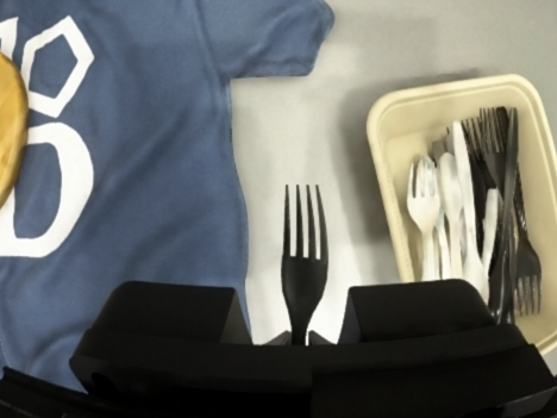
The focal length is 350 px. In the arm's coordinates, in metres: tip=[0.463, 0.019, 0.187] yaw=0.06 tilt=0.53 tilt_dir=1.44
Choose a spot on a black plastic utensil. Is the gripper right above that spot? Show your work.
Black plastic utensil: at (504, 298)
Where the gripper would land: (284, 293)
Error right in the image ≈ 0.162 m
Error up in the image ≈ -0.013 m
Image right, in the arm's axes = (cos(yaw), sin(yaw)) = (cos(0.06), sin(0.06)) = (0.998, 0.060)
Image up, in the arm's axes = (-sin(yaw), cos(yaw)) = (-0.060, 0.998)
Move = error right × image right + error up × image up = 0.162 × (0.998, 0.060) + (-0.013) × (-0.060, 0.998) = (0.162, -0.003) m
Goal = tip + move = (0.463, 0.019) + (0.162, -0.003) = (0.625, 0.016) m
Distance to move = √(0.162² + (-0.003)²) = 0.162 m
Lined up (within 0.02 m)? 0.162 ≥ 0.02, so no
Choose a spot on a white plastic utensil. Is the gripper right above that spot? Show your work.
White plastic utensil: at (480, 279)
Where the gripper would land: (284, 293)
Error right in the image ≈ 0.139 m
Error up in the image ≈ 0.005 m
Image right, in the arm's axes = (cos(yaw), sin(yaw)) = (cos(0.06), sin(0.06)) = (0.998, 0.060)
Image up, in the arm's axes = (-sin(yaw), cos(yaw)) = (-0.060, 0.998)
Move = error right × image right + error up × image up = 0.139 × (0.998, 0.060) + 0.005 × (-0.060, 0.998) = (0.138, 0.013) m
Goal = tip + move = (0.463, 0.019) + (0.138, 0.013) = (0.601, 0.032) m
Distance to move = √(0.138² + 0.013²) = 0.139 m
Lined up (within 0.02 m)? 0.139 ≥ 0.02, so no
